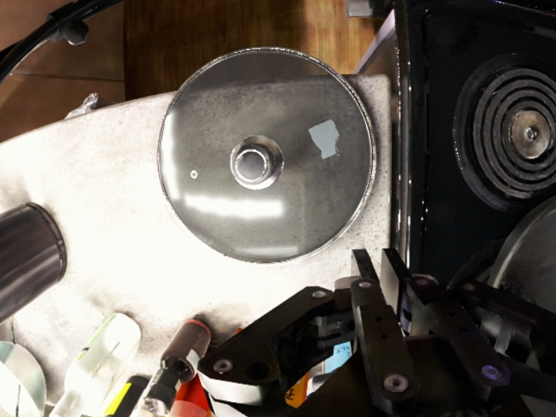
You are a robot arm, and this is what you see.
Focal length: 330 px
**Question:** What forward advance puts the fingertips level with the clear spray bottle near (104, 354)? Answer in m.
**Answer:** About 0.147 m.

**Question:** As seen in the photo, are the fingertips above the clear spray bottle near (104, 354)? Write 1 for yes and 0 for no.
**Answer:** 1.

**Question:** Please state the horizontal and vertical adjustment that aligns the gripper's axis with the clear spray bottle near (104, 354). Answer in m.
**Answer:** 0.322 m to the left, then 0.204 m down.

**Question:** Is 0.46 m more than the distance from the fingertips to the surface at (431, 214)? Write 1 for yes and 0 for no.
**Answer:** 1

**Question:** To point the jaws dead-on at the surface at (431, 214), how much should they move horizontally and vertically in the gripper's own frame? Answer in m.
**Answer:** 0.101 m to the right, then 0.025 m down.

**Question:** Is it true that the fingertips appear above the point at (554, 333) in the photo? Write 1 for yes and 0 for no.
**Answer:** 1.

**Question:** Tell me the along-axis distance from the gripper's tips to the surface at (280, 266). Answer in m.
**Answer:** About 0.232 m.

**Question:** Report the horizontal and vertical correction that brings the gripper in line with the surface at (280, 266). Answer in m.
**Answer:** 0.072 m to the left, then 0.110 m down.

